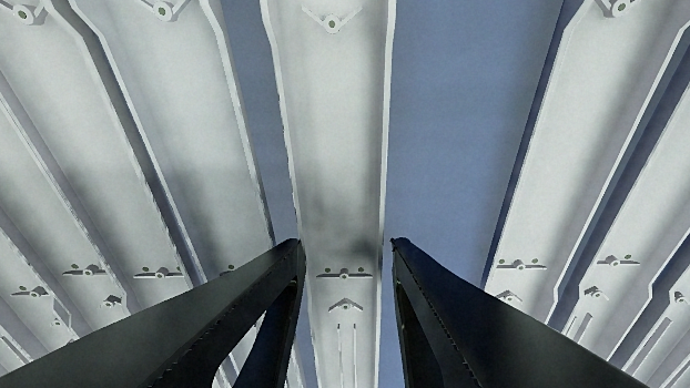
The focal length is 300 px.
Looking at this photo, what's the depth of the spot at pixel (27, 307)?
(A) 123 millimeters
(B) 395 millimeters
(C) 710 millimeters
(D) 220 millimeters
A
Is the spot at pixel (381, 364) found on the right side of the jaws from the camera's view?
(A) Yes
(B) No
A
Estimate how far from the lens the spot at pixel (381, 364) is.
(A) 216 millimeters
(B) 151 millimeters
B
